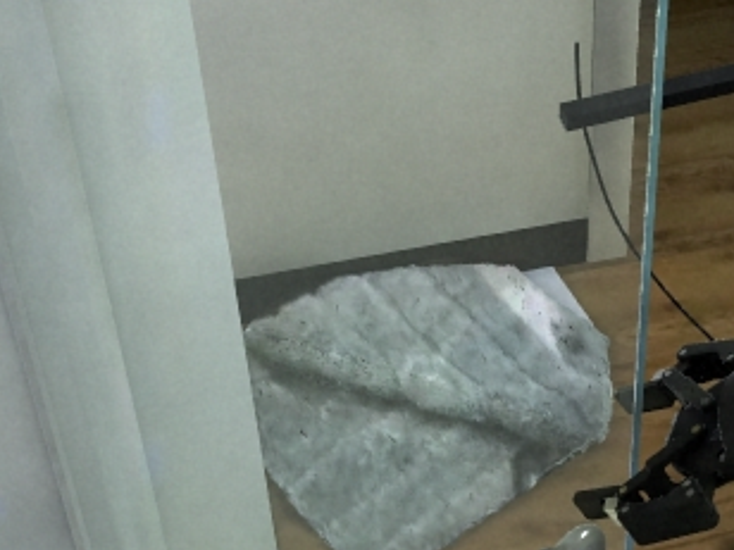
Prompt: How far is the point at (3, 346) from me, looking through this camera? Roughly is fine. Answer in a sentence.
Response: The depth is 7 feet.

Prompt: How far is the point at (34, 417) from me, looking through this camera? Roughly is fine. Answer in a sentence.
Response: The depth is 7 feet.

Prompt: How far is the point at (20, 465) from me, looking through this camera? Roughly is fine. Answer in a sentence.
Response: The depth is 7 feet.

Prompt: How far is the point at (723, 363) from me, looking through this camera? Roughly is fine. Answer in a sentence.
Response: The depth is 4 feet.

